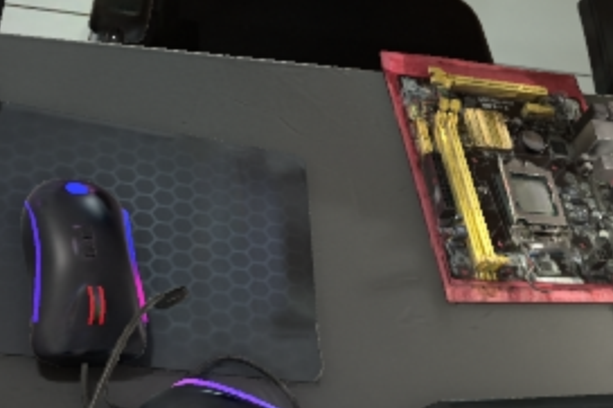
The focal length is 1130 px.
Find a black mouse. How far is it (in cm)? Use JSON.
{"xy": [70, 267], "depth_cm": 62.5}
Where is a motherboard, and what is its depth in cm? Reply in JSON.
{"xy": [478, 217], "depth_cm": 82.5}
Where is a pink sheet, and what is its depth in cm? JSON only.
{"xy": [485, 296], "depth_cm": 79.2}
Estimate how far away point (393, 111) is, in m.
0.870
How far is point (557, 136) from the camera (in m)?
0.929
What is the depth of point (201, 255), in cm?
71.0
